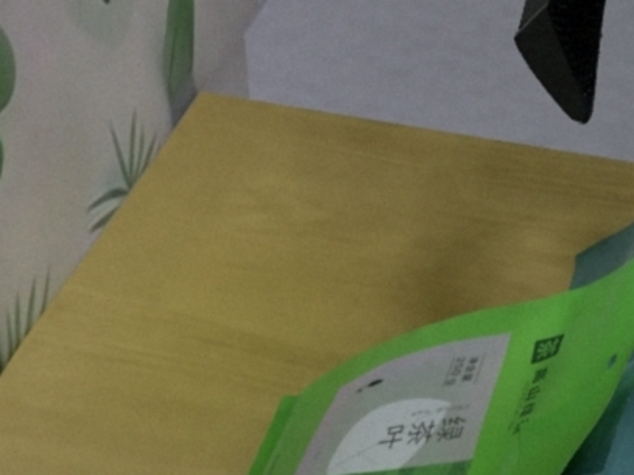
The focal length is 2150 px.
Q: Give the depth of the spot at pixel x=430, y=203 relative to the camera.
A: Its depth is about 117.9 cm.
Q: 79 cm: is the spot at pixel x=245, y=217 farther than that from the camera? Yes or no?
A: Yes
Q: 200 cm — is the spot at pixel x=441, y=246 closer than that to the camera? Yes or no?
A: Yes
